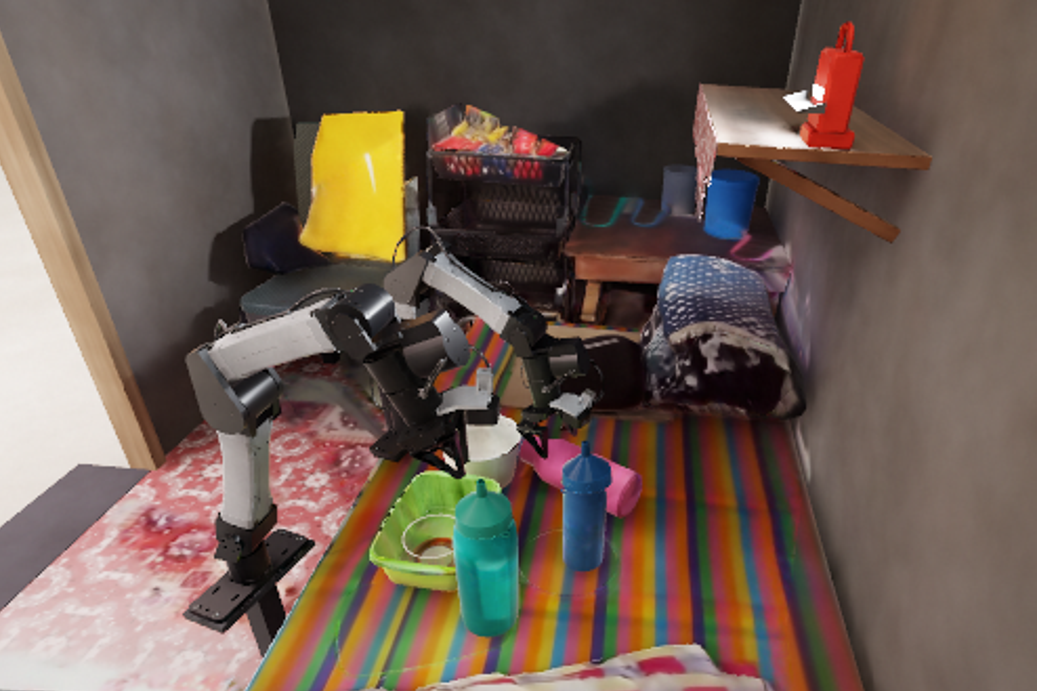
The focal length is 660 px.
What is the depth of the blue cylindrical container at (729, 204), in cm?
197.0
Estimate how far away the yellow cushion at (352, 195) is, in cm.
191.0
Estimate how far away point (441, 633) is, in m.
1.060
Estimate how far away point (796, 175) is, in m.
1.065
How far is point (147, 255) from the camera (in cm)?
179.2
